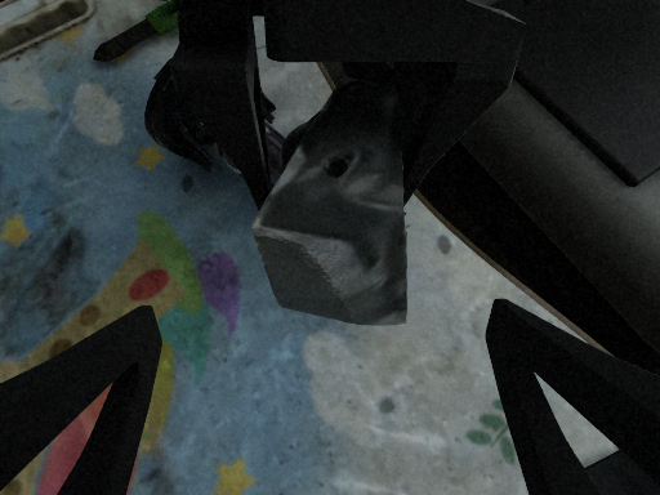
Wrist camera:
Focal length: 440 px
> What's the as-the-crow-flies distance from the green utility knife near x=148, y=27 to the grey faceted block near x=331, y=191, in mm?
Approximately 283 millimetres.
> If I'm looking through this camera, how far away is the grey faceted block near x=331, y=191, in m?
Approximately 0.145 metres.
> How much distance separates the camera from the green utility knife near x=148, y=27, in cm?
Approximately 34.0 centimetres.
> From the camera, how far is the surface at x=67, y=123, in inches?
Approximately 12.5 inches.
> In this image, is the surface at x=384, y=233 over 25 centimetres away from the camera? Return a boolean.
False
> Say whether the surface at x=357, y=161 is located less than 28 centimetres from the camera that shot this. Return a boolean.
True
